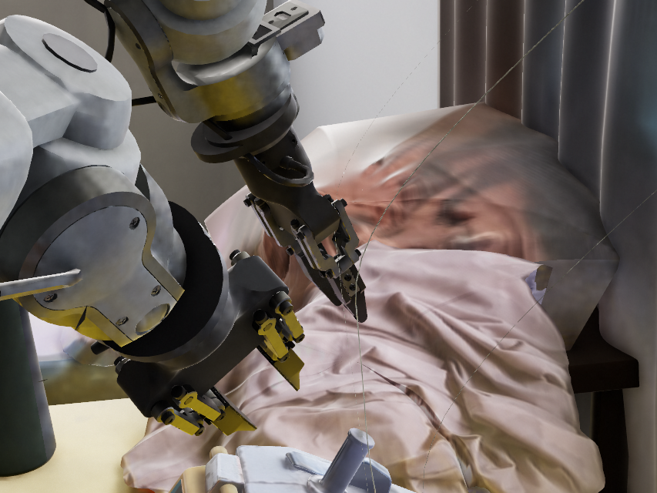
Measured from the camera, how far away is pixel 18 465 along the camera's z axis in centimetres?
114.4

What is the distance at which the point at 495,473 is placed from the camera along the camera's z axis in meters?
1.093

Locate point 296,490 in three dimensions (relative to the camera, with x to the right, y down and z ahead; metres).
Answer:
(-0.012, 0.090, 0.550)

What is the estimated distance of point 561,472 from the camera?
3.620 feet

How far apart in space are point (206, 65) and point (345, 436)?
292 mm

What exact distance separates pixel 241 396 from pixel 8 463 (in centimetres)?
18.6

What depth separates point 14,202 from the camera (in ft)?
1.472

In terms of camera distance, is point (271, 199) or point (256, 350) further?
point (256, 350)

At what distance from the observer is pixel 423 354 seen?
46.37 inches

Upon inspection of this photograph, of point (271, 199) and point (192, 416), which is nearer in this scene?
point (192, 416)

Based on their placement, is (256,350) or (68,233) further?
(256,350)

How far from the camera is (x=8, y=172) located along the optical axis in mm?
432

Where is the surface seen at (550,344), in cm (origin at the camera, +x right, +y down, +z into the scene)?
(18.0, 8.0, 120.7)

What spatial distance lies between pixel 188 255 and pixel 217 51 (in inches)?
14.47

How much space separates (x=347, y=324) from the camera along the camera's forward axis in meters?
1.193

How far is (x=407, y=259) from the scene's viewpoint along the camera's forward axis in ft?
4.079

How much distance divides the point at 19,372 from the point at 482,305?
14.63 inches
